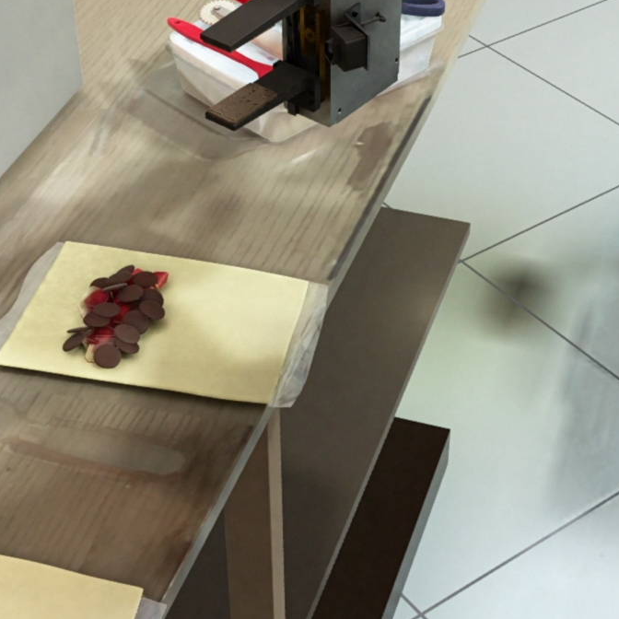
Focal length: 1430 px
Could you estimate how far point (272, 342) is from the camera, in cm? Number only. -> 116.9
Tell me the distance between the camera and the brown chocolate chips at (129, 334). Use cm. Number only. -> 115.8
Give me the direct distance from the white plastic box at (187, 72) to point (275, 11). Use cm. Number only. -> 53.7
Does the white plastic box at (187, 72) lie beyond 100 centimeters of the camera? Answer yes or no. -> yes
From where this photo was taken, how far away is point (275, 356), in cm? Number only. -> 115.6
